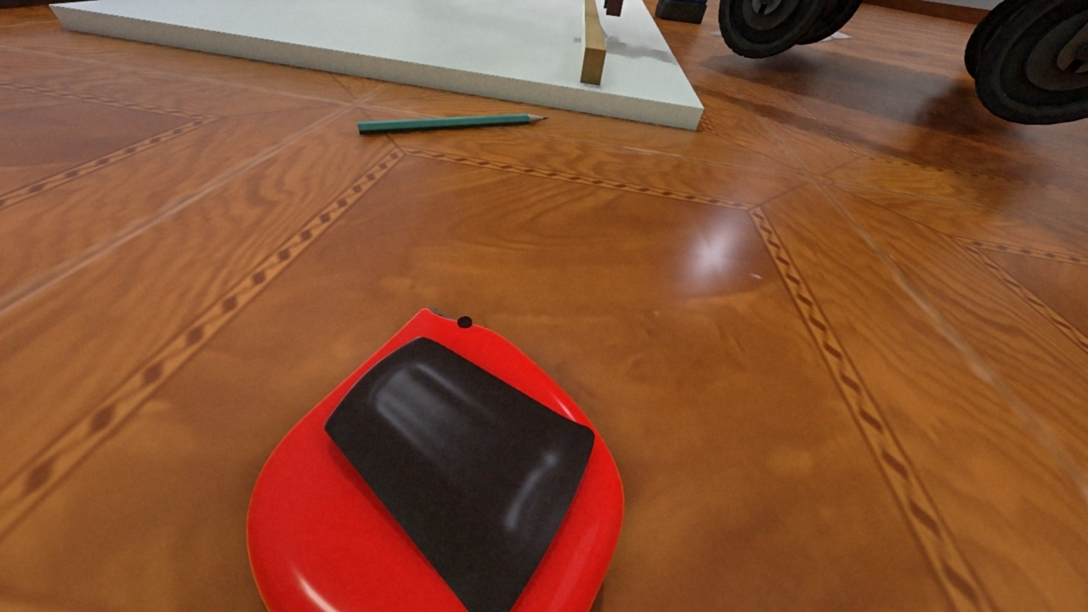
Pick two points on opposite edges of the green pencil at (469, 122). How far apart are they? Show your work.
True size ≈ 15.4 cm
Edges: (358, 128), (544, 119)
Apparent size = √((544 − 358)² + (128 − 119)²) = 186 px
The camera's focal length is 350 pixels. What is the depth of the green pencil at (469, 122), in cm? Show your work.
Depth = focal length × true size / apparent size = 350 × 15.4 / 186 = 29.0 cm
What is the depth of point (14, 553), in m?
0.083
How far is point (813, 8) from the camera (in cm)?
54.1
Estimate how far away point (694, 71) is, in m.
0.548
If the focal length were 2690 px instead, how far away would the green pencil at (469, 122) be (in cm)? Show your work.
Depth = focal length × true size / apparent size = 2690 × 15.4 / 186 = 222.7 cm
